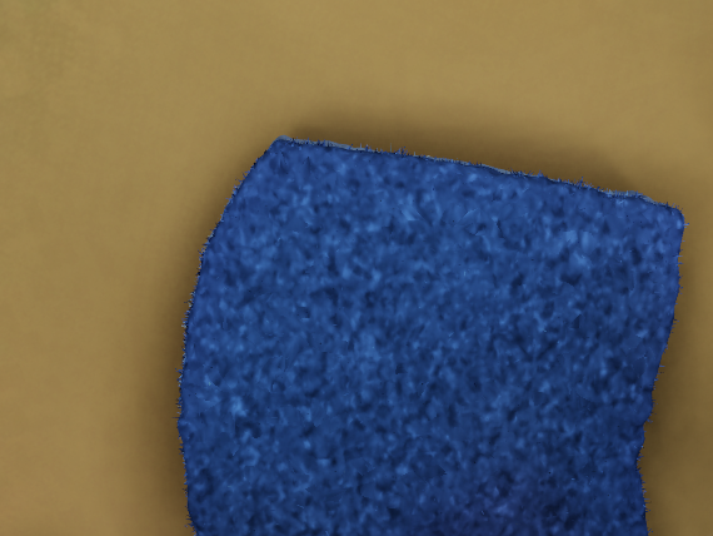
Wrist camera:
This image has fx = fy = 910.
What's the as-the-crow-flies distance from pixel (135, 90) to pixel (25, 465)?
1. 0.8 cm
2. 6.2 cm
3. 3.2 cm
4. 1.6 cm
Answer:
2
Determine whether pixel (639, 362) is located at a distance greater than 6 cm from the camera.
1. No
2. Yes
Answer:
2
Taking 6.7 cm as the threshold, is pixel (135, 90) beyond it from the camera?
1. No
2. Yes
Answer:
2
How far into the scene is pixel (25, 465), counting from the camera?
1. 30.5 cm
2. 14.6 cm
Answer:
2
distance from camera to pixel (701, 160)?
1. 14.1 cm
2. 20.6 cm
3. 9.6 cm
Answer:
1
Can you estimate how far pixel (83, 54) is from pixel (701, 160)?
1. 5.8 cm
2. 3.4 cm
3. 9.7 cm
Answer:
3
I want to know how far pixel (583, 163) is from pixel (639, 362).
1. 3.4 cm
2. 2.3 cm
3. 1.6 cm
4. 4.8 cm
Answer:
1
